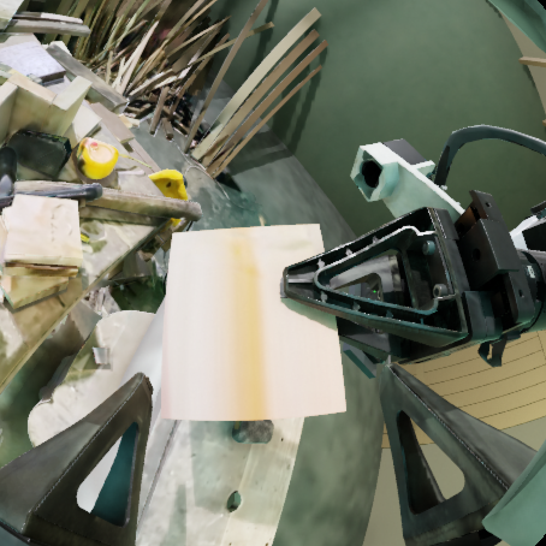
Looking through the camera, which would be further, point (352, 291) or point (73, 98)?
point (352, 291)

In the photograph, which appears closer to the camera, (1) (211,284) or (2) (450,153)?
(1) (211,284)

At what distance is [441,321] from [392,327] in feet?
0.081

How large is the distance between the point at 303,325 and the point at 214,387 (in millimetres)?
43

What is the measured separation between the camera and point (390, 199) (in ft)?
0.558

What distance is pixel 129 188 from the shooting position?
0.352 metres

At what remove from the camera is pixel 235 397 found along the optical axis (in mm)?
95

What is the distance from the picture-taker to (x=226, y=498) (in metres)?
0.155

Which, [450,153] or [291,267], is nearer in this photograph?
[291,267]

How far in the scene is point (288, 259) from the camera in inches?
4.76

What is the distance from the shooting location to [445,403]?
0.212 ft

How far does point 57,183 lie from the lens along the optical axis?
234 millimetres

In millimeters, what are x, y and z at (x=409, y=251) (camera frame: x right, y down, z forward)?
(65, -10, 116)

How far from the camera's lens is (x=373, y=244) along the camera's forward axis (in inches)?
4.38

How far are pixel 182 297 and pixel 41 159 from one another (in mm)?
312

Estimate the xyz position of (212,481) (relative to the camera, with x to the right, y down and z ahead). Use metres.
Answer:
(-0.042, 0.156, 0.155)

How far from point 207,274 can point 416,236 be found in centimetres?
9.4

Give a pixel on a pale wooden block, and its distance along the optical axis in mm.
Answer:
[213, 327], 106 mm
